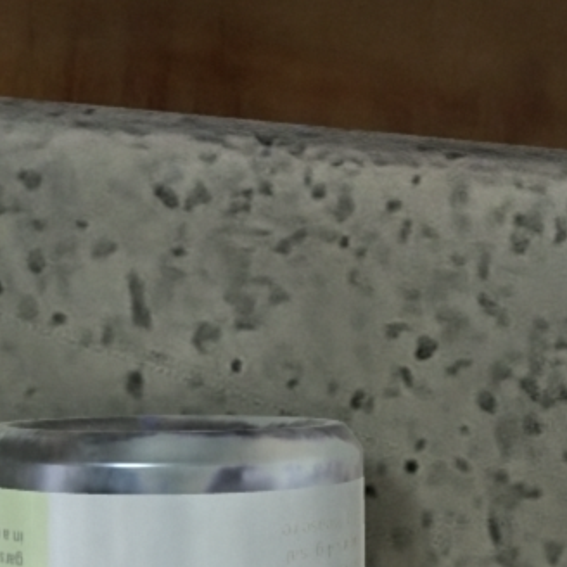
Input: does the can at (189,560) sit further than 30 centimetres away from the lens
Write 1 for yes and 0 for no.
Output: 0
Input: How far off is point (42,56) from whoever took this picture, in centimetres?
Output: 105.0
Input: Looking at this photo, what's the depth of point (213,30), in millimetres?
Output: 1080
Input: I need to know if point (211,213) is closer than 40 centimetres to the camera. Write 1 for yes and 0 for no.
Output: 1
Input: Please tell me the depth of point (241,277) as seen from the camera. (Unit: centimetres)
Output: 19.0
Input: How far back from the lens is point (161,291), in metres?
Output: 0.188
